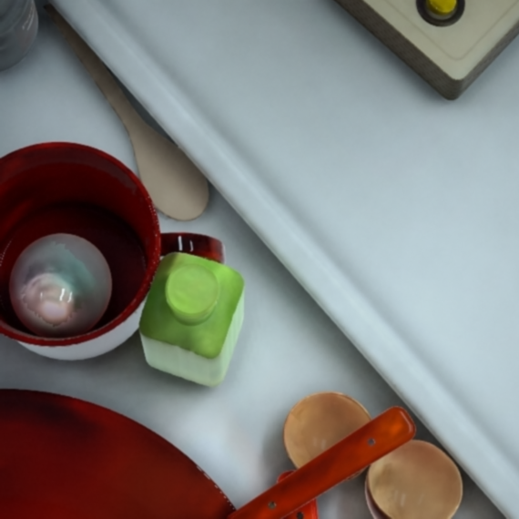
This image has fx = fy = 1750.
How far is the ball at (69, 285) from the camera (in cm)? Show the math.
True size ≈ 4.6 cm
Endpoints: (9, 285), (111, 285)
Size in pixels = 111 − 9 = 102 px
Distance = focal length × true size / size in pixels = 1750 × 4.6 / 102 = 78.9 cm
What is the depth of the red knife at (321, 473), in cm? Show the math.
True size ≈ 1.5 cm
Endpoints: (312, 459), (331, 487)
Size in pixels = √((331 − 312)² + (487 − 459)²) = 34 px
Distance = focal length × true size / size in pixels = 1750 × 1.5 / 34 = 77.2 cm
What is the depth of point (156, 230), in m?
0.752
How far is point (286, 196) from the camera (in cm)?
83.8
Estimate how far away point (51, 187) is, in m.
0.803
